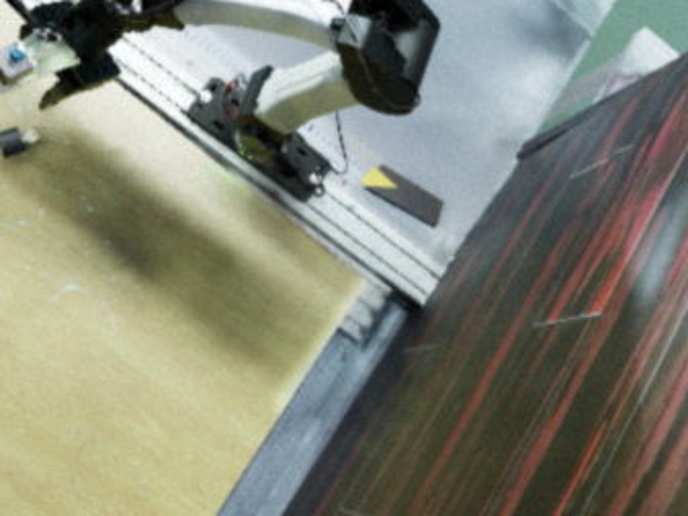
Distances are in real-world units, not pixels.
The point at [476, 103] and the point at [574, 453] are 754 millimeters apart.
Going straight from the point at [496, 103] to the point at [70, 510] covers 810 millimeters.
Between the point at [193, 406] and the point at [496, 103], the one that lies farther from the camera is the point at [496, 103].
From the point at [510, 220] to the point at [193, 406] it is 465 millimeters.
